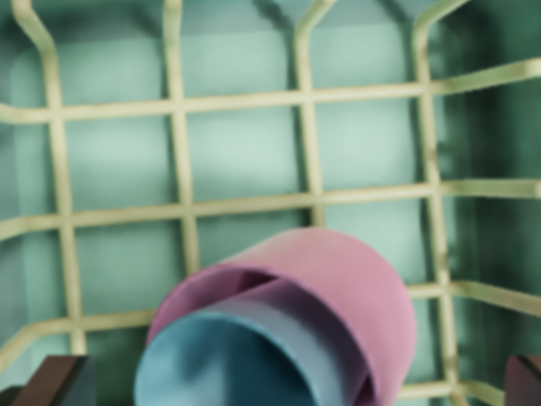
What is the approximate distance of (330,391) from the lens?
0.501 ft

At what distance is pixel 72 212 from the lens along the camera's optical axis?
0.200m

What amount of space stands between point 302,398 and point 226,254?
0.039 m

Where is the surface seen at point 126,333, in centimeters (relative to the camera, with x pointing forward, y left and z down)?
(20.7, 3.5, 3.2)

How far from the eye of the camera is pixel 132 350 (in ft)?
0.682

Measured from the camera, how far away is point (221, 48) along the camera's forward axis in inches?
8.18

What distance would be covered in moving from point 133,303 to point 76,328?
0.050 feet

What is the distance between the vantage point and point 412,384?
0.213m

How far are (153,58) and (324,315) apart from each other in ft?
0.259

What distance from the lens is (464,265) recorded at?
0.218m

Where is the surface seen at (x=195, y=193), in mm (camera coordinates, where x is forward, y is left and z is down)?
(208, 19, -2)

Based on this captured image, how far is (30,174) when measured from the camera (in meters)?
0.203

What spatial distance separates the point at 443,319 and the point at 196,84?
3.31 inches

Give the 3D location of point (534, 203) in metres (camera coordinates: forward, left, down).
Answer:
(0.205, -0.063, 0.000)

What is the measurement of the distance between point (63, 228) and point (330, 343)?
0.240 ft

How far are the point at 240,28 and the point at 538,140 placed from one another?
0.250ft

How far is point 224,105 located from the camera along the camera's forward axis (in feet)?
0.665

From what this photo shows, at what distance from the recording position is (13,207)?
0.666 feet
